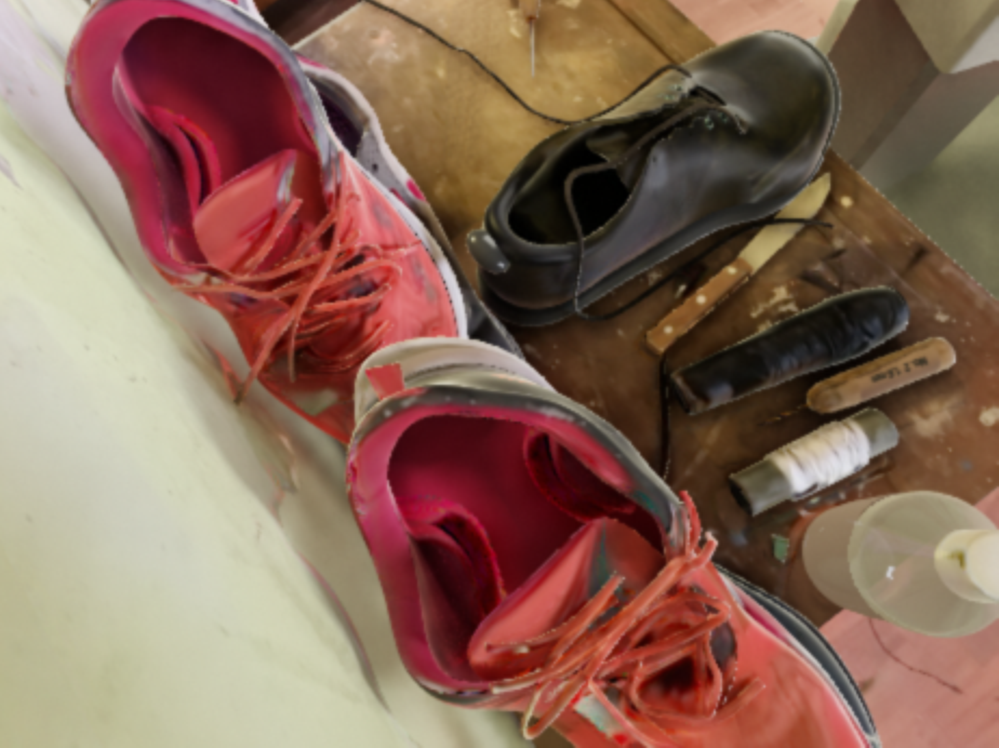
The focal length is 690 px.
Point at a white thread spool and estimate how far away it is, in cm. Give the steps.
Position in the image: (833, 459)
Edges: (737, 502), (891, 421)
Apparent size = sqrt((891 - 737)^2 + (502 - 421)^2) = 174 px
Physical size ≈ 10.1 cm
Depth = focal length * physical size / apparent size = 690 * 10.1 / 174 = 40.1 cm
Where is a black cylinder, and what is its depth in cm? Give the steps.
Position in the image: (779, 353)
Edges: (672, 391), (908, 303)
Apparent size = sqrt((908 - 672)^2 + (391 - 303)^2) = 252 px
Physical size ≈ 15.2 cm
Depth = focal length * physical size / apparent size = 690 * 15.2 / 252 = 41.6 cm
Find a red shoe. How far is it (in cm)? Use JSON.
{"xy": [223, 111], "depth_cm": 34.7}
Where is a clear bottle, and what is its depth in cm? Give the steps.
Position in the image: (863, 569)
Edges: (900, 492), (900, 626)
Apparent size = 626 - 492 = 134 px
Physical size ≈ 6.2 cm
Depth = focal length * physical size / apparent size = 690 * 6.2 / 134 = 31.9 cm
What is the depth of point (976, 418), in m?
0.431
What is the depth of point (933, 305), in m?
0.455
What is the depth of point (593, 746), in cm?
27.8
